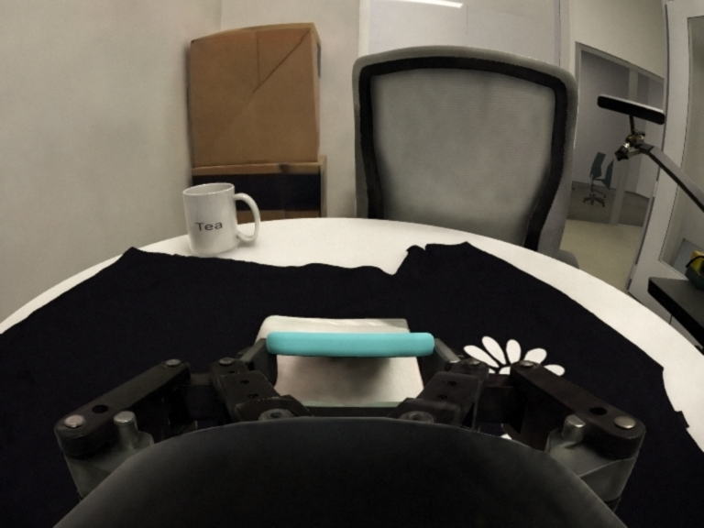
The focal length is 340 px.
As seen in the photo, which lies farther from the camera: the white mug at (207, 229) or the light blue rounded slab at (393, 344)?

The white mug.

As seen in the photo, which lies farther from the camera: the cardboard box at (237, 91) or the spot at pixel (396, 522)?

The cardboard box at (237, 91).

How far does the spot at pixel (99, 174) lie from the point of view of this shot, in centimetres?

About 72.8 centimetres.

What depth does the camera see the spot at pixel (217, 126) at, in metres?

About 1.201 metres.

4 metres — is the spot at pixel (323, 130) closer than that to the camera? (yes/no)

Yes.

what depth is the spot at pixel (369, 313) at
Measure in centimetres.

About 34.6 centimetres.

